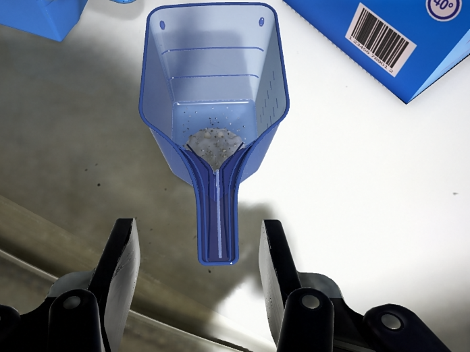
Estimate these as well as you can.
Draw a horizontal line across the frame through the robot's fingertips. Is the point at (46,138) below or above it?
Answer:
above
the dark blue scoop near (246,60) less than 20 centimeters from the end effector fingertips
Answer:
yes
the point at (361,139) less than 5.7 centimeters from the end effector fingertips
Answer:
no
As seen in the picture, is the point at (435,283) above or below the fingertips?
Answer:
below
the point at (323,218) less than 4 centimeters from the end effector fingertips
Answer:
no
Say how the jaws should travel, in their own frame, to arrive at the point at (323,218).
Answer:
6.9 centimeters to the right, 3.4 centimeters down, 5.9 centimeters forward
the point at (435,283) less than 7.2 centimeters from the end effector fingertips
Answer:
no
